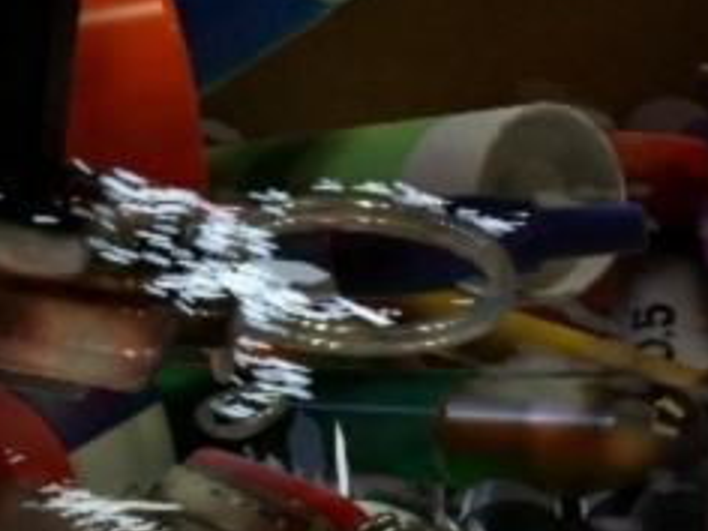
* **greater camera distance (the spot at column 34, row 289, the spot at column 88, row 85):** spot at column 88, row 85
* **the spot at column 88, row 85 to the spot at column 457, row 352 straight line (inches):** 2.5
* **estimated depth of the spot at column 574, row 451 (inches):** 19.8
